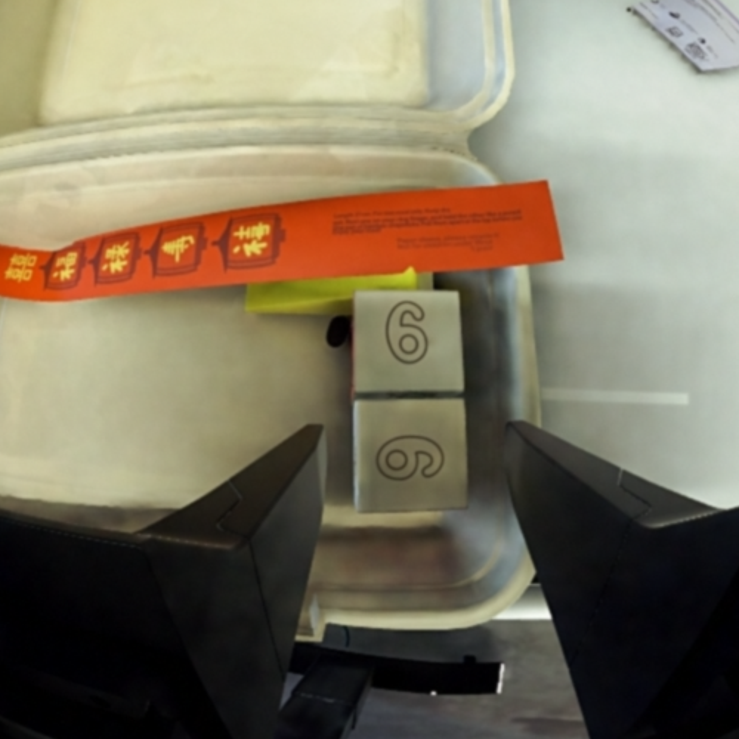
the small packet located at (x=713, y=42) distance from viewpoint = 16 cm
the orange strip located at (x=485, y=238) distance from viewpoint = 14 cm
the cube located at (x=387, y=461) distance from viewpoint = 12 cm
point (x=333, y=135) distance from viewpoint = 14 cm
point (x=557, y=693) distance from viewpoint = 85 cm
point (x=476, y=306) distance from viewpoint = 14 cm
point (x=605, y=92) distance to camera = 17 cm
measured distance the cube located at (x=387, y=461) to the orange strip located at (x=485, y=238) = 7 cm
